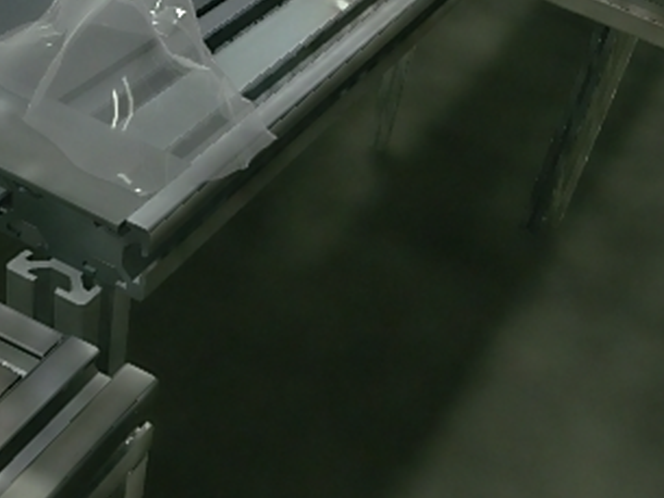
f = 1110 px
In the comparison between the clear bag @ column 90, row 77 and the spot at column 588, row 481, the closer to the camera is the clear bag @ column 90, row 77.
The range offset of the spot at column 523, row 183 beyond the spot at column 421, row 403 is 0.43 meters.
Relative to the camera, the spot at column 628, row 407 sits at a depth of 1.45 meters.
